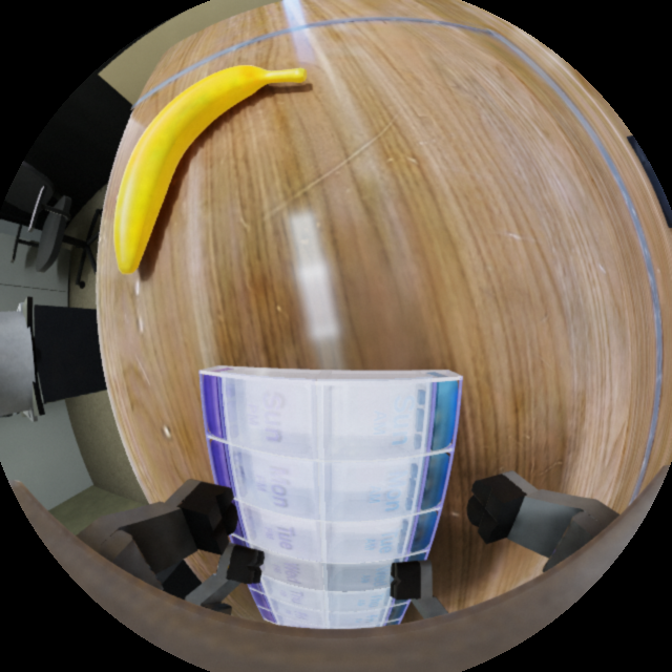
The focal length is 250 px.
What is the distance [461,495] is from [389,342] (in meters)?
0.095

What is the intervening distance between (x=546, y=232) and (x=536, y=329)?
0.058 metres

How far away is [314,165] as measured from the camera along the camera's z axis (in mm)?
109

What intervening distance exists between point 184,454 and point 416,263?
0.549ft

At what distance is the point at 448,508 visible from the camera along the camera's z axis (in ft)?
0.341

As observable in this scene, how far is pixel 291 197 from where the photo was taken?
11.0cm

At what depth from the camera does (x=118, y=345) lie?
0.408 feet

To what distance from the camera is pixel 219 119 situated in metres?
0.115

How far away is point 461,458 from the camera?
0.339 feet

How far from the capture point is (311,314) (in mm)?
110

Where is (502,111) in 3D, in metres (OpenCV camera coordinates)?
(0.119, -0.160, 0.094)

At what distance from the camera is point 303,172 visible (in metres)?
0.109

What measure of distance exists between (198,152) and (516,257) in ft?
0.668

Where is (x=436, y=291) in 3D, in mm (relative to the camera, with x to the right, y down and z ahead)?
(45, -20, 104)

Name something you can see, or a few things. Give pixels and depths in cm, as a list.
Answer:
- yellow banana [172,133]: 9.2 cm
